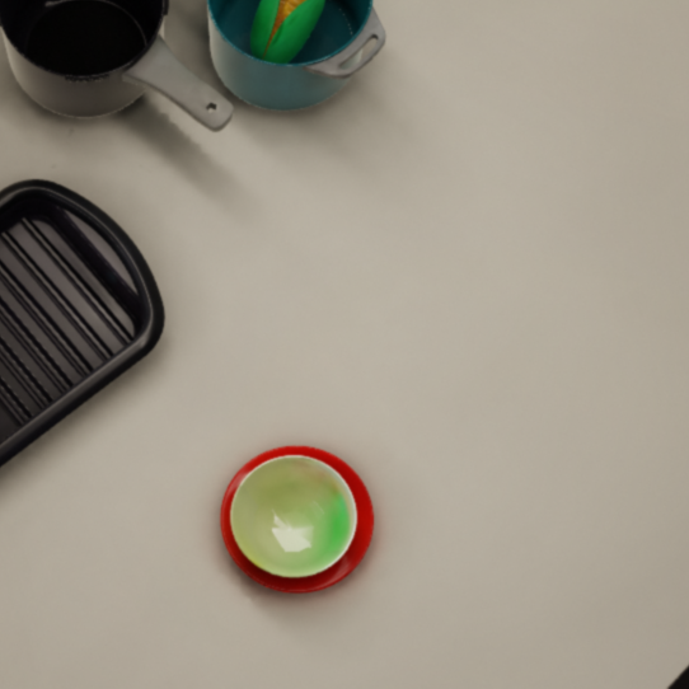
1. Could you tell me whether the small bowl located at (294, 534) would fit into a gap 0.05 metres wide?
Nope.
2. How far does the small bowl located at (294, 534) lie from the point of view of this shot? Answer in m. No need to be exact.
About 1.7 metres.
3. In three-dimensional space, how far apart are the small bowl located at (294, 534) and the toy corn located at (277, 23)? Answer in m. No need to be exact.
About 0.4 metres.
